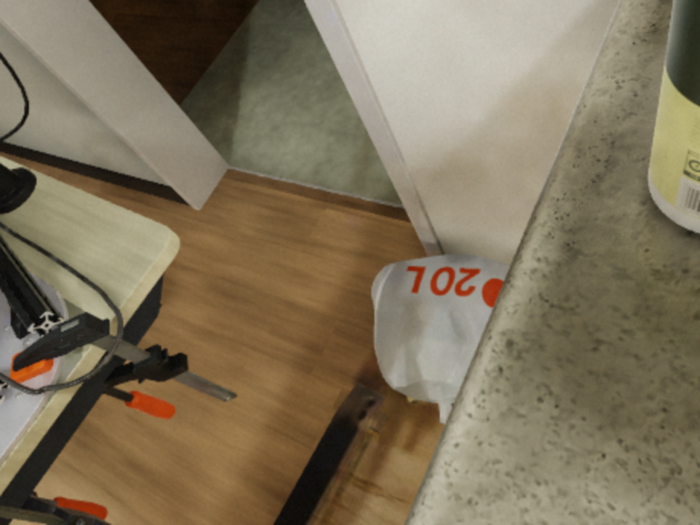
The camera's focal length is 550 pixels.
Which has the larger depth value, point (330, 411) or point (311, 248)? point (311, 248)
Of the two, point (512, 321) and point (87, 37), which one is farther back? point (87, 37)
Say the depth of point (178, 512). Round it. 1.3 metres
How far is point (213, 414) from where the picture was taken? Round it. 1.4 metres
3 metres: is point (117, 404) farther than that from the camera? nope
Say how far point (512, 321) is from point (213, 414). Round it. 1.2 metres
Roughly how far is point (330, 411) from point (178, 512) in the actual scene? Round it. 0.4 metres
